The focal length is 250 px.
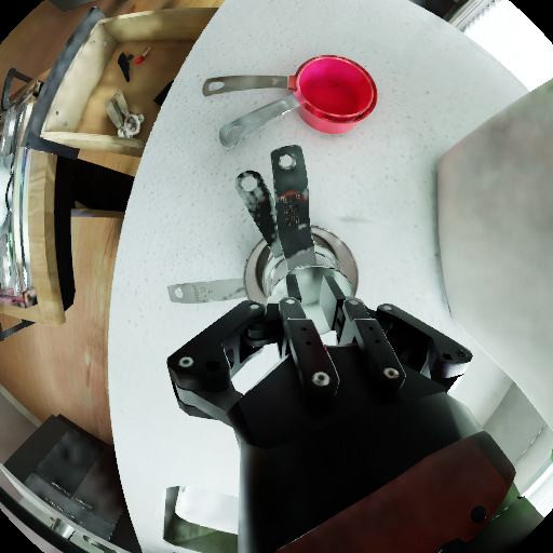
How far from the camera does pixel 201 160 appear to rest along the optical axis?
0.210m

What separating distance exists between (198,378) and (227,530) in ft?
2.443

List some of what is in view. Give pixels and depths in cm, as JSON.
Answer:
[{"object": "red measuring cup", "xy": [327, 78], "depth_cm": 18.2}, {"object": "open wooden drawer", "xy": [66, 95], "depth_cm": 25.5}]

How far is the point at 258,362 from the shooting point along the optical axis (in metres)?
0.251

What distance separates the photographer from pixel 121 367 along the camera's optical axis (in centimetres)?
25.9

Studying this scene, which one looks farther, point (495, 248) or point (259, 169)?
point (259, 169)

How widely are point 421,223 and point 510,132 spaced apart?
136 mm

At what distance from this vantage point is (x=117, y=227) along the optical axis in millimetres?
1118

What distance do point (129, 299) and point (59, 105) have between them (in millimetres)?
417

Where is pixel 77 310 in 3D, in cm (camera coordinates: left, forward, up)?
(127.4, 122.5, -21.7)

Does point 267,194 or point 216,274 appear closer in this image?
point 267,194

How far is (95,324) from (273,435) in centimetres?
164.7

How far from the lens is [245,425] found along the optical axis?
0.062 metres

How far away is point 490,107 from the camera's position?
18.2 centimetres

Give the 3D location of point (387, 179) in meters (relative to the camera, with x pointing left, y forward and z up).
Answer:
(-0.106, 0.211, 0.093)

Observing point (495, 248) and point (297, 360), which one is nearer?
point (297, 360)

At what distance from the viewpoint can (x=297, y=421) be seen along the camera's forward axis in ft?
0.210

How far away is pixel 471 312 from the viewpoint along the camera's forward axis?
176mm
